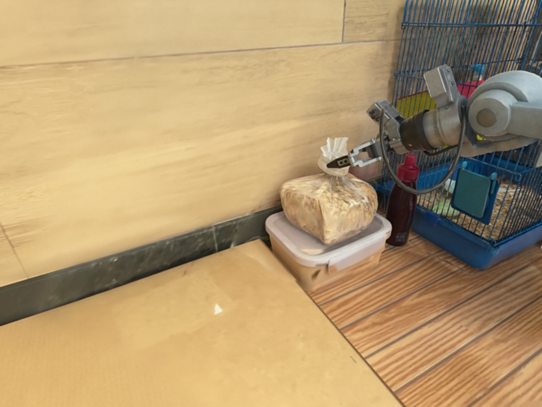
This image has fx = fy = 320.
- the blue wire cage at (475, 198) depth value (centimeters): 68
- camera depth of the point at (377, 298) (centimeters): 69
- the blue wire cage at (475, 198) distance from the point at (469, 106) (centimeters): 28
